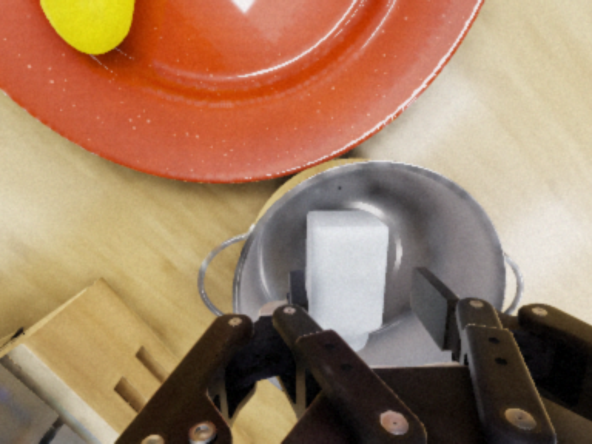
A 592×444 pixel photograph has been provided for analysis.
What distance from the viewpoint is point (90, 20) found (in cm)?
13.7

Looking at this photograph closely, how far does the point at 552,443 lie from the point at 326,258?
0.106 meters

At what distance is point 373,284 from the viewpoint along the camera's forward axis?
0.166m

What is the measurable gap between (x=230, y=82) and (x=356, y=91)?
0.208ft

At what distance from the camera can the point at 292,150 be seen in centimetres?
16.6

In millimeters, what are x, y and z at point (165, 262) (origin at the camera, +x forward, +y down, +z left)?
(201, 24, 76)

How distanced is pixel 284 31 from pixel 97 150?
0.348 ft

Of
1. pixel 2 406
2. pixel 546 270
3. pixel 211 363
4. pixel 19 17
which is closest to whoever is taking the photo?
pixel 211 363

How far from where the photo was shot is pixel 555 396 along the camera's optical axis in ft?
0.358

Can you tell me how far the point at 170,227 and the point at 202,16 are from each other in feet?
0.361

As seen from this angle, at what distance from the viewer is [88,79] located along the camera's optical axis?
0.521ft

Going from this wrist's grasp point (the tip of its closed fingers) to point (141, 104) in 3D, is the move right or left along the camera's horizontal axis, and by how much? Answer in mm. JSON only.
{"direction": "left", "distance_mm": 103}

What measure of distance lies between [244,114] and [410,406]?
0.139 m

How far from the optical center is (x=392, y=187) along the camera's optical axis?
19.5 cm

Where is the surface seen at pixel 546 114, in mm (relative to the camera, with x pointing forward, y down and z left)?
(191, -59, -138)

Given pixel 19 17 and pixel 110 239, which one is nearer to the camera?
pixel 19 17

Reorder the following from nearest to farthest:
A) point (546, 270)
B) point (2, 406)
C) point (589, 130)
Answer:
1. point (2, 406)
2. point (589, 130)
3. point (546, 270)

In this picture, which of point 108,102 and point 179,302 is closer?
point 108,102

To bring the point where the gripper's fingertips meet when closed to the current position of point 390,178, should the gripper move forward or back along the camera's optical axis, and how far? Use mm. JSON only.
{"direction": "forward", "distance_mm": 21}

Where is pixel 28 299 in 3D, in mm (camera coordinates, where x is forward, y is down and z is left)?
(202, 46, 158)

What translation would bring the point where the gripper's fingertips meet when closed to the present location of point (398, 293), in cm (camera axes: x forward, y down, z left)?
(4.1, 1.4, -3.3)

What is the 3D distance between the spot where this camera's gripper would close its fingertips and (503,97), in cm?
12.9

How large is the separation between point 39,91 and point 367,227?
6.34 inches

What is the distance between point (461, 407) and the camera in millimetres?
80

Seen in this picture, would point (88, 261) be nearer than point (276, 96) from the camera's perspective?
No

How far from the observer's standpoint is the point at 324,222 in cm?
16.9

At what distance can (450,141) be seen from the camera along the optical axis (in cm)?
19.2
